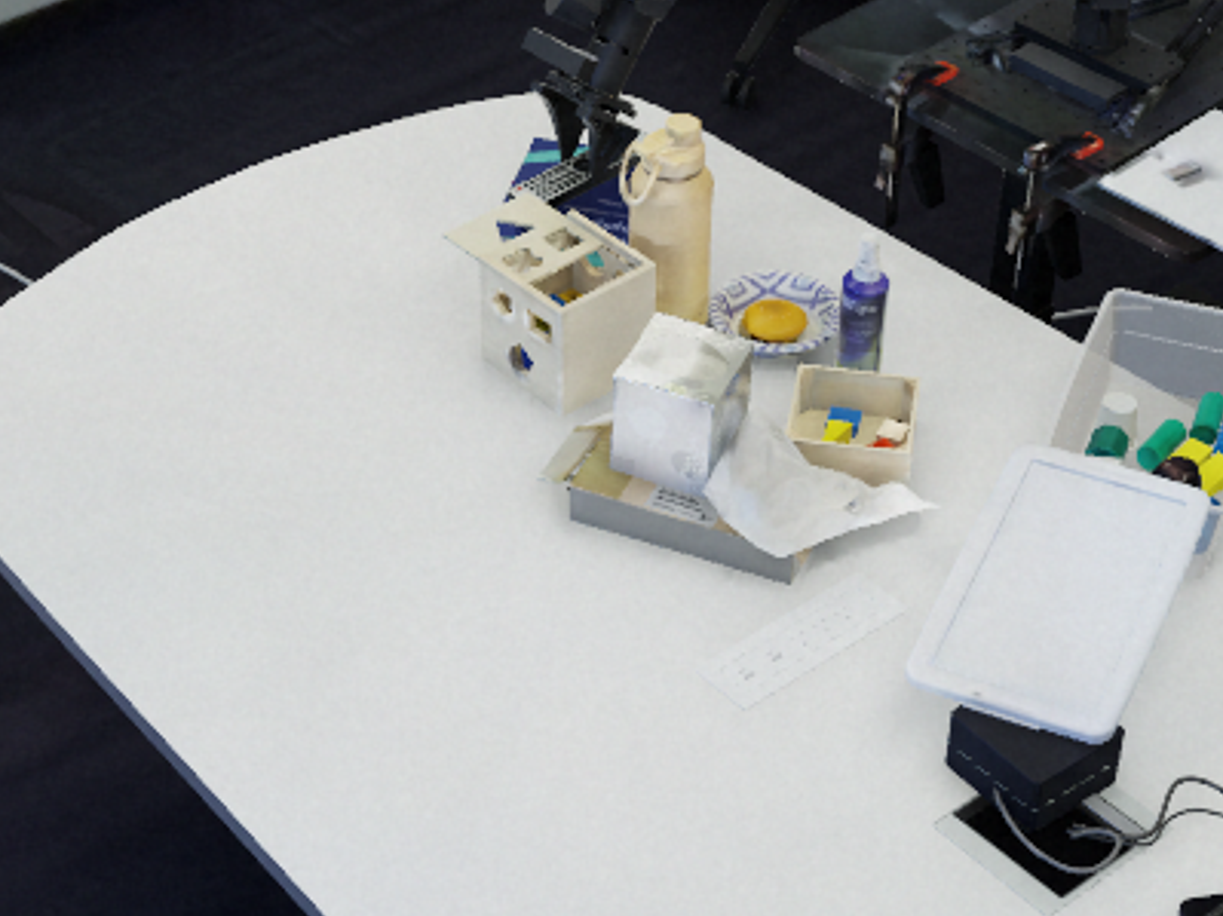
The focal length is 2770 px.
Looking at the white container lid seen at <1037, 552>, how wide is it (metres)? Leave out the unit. 0.21
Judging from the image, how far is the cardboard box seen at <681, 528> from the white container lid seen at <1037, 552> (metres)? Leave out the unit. 0.36
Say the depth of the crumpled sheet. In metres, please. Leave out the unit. 2.83
